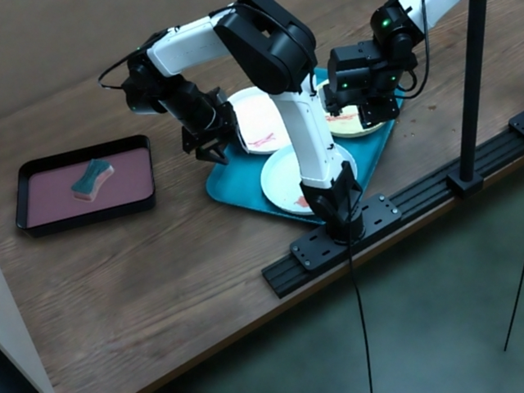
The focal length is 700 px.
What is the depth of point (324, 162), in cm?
108.1
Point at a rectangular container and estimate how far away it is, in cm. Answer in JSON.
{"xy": [34, 210], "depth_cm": 137.5}
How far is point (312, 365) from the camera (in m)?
1.914
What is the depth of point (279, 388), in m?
1.881
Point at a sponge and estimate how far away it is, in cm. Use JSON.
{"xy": [94, 178], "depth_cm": 139.0}
